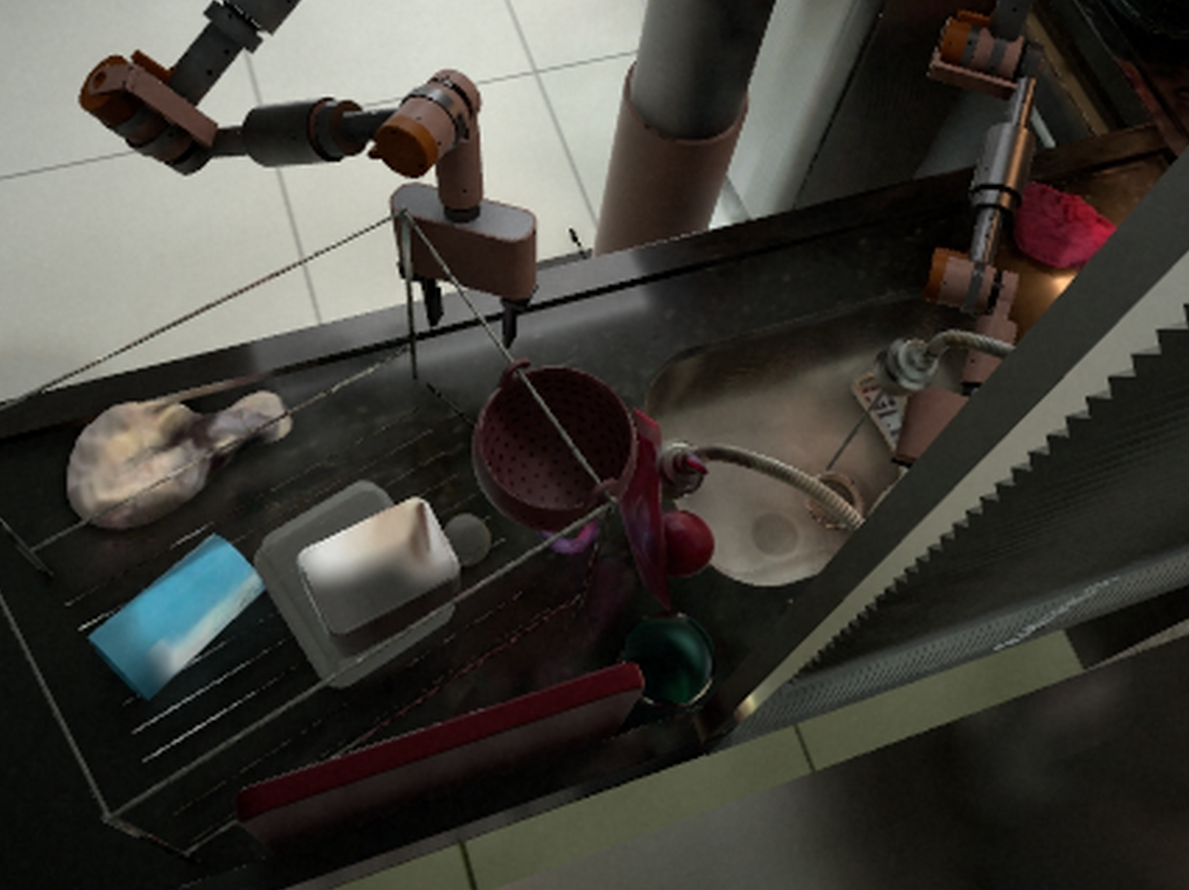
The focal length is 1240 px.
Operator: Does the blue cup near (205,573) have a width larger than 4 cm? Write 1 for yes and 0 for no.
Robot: 1
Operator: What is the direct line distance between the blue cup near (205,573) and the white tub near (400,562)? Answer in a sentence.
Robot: The white tub near (400,562) lies at a distance from the blue cup near (205,573) of about 19.6 cm.
